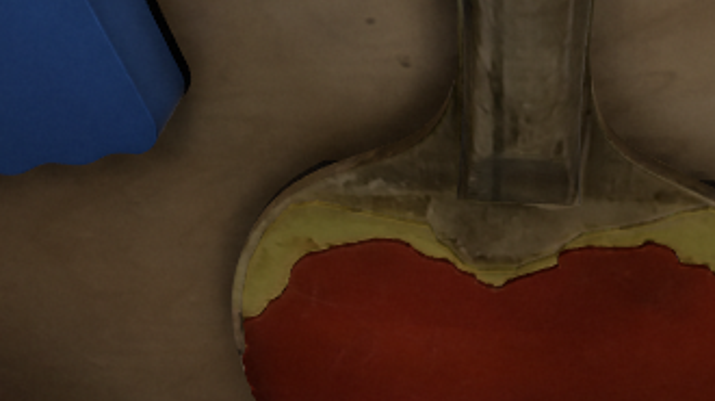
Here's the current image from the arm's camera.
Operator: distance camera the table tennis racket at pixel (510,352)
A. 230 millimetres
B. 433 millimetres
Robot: A
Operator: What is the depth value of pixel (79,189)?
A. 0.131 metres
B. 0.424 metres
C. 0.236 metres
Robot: C
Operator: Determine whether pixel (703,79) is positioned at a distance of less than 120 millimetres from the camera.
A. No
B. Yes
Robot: A
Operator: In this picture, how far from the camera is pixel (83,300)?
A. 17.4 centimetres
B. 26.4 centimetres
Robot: B
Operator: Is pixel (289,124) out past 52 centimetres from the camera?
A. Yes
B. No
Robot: B
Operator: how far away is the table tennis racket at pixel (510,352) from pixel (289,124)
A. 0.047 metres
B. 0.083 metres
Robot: B
